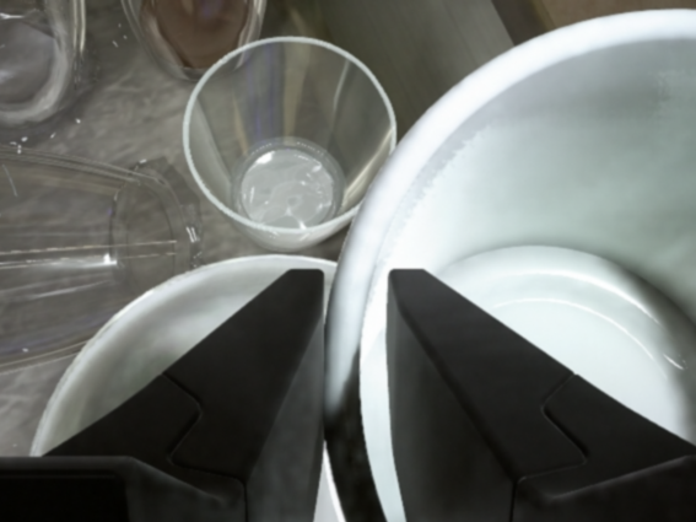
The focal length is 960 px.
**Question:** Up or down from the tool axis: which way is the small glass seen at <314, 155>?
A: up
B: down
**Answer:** B

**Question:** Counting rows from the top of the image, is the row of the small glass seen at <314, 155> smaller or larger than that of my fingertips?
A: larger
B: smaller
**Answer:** B

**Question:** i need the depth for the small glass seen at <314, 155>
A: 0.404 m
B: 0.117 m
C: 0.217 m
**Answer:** A

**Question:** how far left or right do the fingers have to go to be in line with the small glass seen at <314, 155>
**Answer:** Left 0.007 m.

